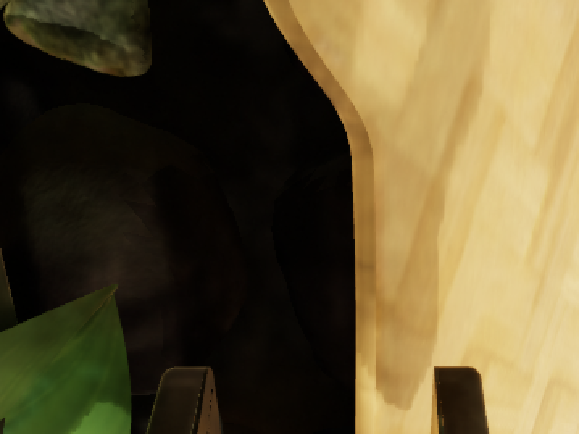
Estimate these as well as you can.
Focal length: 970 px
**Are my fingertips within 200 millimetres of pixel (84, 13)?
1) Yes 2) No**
1)

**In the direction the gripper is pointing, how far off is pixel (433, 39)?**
0.4 inches

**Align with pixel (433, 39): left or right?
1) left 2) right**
2)

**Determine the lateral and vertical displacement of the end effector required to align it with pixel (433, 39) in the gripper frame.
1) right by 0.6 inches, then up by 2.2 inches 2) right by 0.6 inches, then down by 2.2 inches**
1)

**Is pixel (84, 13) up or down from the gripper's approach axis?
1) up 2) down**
1)

